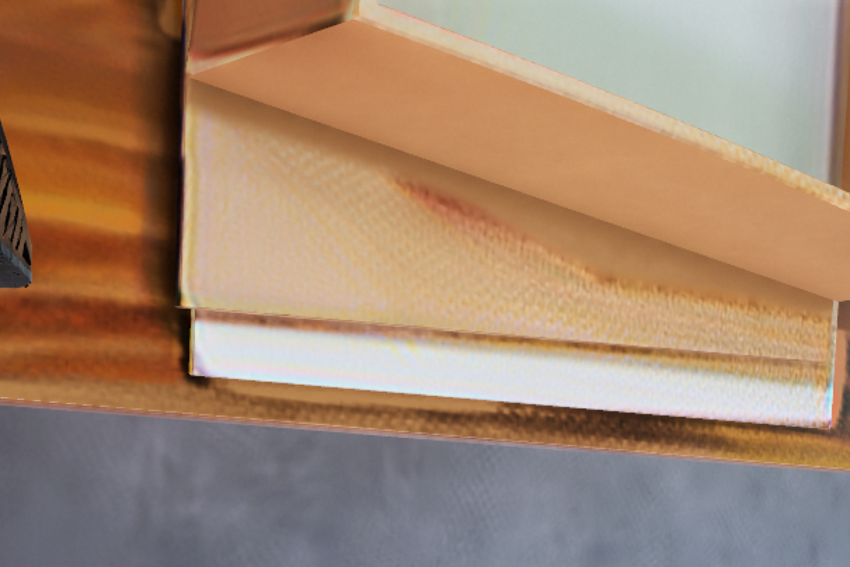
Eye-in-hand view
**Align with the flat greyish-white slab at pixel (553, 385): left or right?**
Right

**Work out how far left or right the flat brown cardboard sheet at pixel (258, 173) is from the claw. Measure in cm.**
0.6 cm to the right

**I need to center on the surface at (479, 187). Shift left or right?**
Right

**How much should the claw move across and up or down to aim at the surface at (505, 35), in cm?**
6.2 cm to the right, then 14.3 cm up

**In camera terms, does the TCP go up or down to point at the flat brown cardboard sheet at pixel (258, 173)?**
Up

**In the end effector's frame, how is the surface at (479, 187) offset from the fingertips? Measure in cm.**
5.4 cm to the right, then 9.9 cm up, then 15.6 cm forward

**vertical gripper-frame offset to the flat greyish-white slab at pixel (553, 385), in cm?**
4.7 cm up

